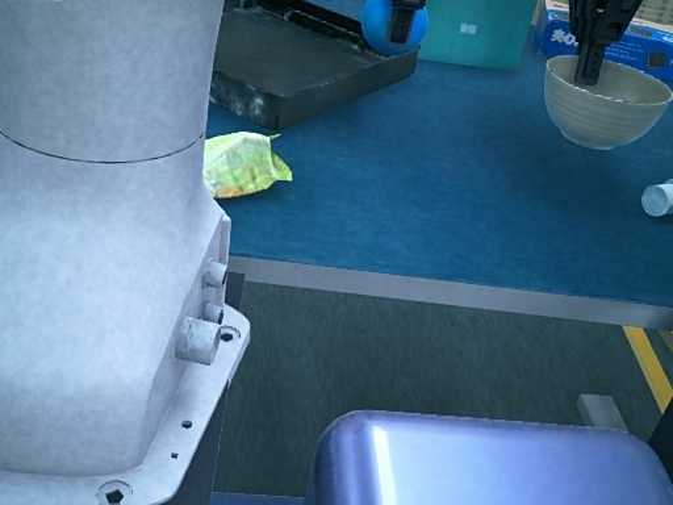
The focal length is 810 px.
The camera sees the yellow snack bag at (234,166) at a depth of 66.4 cm.
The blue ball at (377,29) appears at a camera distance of 77.1 cm.
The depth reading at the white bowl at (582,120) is 72.8 cm.
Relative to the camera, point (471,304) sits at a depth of 64.4 cm.
